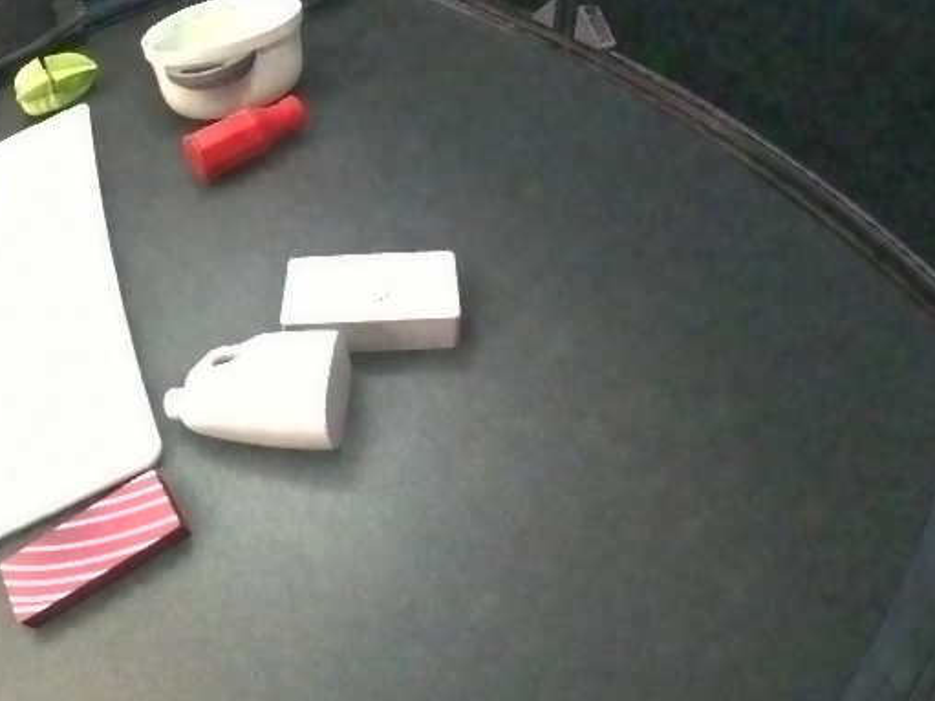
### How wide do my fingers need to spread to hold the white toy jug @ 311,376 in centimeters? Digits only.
4.0

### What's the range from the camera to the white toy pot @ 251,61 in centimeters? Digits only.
31.1

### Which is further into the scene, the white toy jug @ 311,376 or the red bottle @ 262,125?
red bottle

